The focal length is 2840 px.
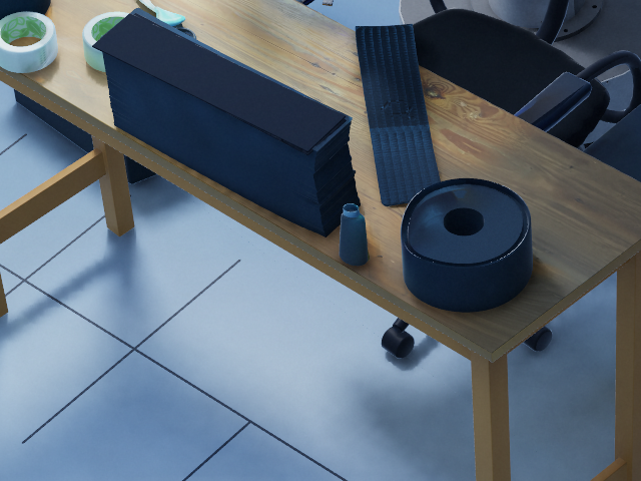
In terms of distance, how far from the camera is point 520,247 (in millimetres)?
4180

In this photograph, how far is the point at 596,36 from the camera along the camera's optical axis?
209.19 inches

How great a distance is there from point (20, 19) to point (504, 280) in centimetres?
101.7

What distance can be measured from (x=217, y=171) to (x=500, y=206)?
1.544 ft

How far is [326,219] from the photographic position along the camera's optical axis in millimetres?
4330

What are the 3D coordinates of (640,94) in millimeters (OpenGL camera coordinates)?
(551, 251, -4894)

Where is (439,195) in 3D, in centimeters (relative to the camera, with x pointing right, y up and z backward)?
(17.8, 6.7, -426.9)

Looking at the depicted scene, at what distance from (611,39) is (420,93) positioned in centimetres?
84.6

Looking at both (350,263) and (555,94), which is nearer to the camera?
(350,263)

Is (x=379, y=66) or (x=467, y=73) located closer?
(x=379, y=66)

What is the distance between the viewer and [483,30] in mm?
5060

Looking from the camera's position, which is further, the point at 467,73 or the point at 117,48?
the point at 467,73

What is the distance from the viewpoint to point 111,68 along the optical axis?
4.464 meters

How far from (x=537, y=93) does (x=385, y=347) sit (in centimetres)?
58.5

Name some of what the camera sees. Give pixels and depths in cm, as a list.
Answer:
- dark rectangular block (221, 73): 434.7 cm
- dark strip (411, 159): 444.8 cm
- thick dark cylinder (445, 262): 416.9 cm
- small dark tapered cylinder (355, 242): 426.0 cm
- white roll (39, 21): 469.6 cm

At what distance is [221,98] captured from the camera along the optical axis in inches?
169.60

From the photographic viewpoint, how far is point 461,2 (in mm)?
5409

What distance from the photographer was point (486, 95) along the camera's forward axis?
494.6 centimetres
